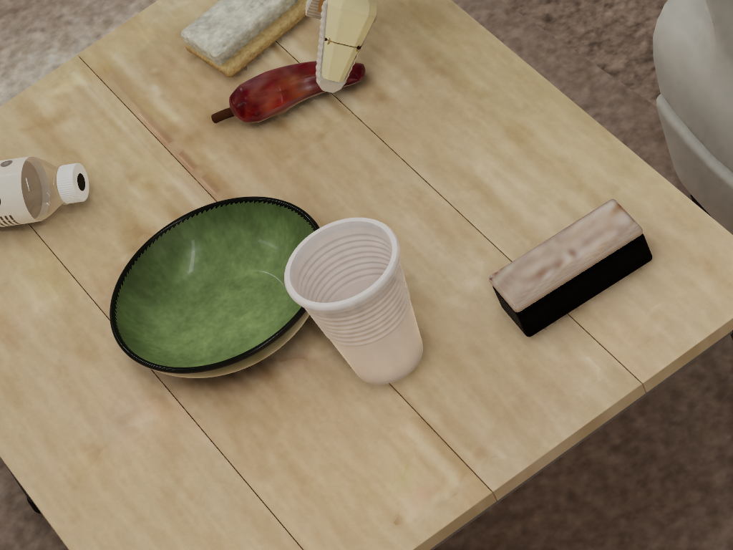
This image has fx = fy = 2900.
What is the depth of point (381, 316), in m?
2.416
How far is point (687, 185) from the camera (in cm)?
309.5
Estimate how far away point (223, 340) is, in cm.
257.7
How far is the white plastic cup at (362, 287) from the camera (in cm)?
251.3
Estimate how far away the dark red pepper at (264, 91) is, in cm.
283.3
